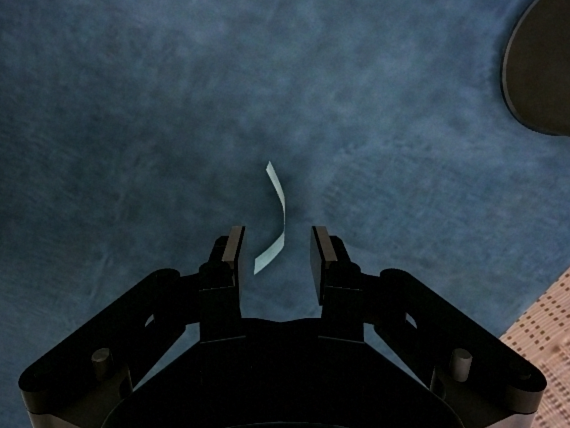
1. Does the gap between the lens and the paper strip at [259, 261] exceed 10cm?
Yep
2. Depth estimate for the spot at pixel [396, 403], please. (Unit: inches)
3.4in
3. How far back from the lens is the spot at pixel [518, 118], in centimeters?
20.3cm
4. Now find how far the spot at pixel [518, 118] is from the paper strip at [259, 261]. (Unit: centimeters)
17.1cm
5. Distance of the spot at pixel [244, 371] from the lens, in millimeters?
83mm
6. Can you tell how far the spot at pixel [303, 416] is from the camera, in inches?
3.3in
